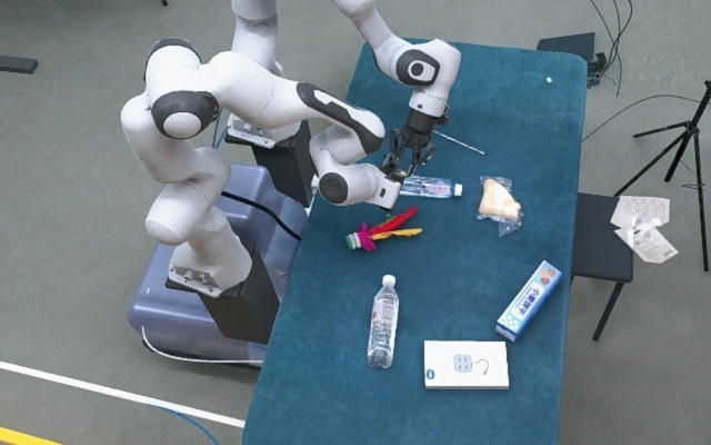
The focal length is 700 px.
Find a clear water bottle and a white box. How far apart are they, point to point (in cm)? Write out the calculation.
Clear water bottle: at (378, 352), depth ≈ 165.3 cm
White box: at (443, 361), depth ≈ 166.7 cm
Offset in the image plane ≈ 15.8 cm
Depth offset = 166.7 - 165.3 = 1.4 cm
Straight-line distance = √(offset in the image plane² + depth offset²) = √(15.8² + 1.4²) = 15.9 cm
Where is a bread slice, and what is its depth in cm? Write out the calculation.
Pixel: (501, 197)
Edges: (476, 203), (522, 209)
Size in pixels = √((522 - 476)² + (209 - 203)²) = 46 px
Actual size ≈ 12.1 cm
Depth = focal length · actual size / size in pixels = 700 · 12.1 / 46 = 184.1 cm
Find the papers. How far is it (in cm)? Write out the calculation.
Pixel: (641, 238)
Edges: (631, 225), (665, 260)
Size in pixels = √((665 - 631)² + (260 - 225)²) = 49 px
Actual size ≈ 14.2 cm
Depth = focal length · actual size / size in pixels = 700 · 14.2 / 49 = 202.9 cm
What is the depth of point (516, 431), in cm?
158.7
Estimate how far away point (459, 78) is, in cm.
217.7
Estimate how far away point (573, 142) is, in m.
2.006
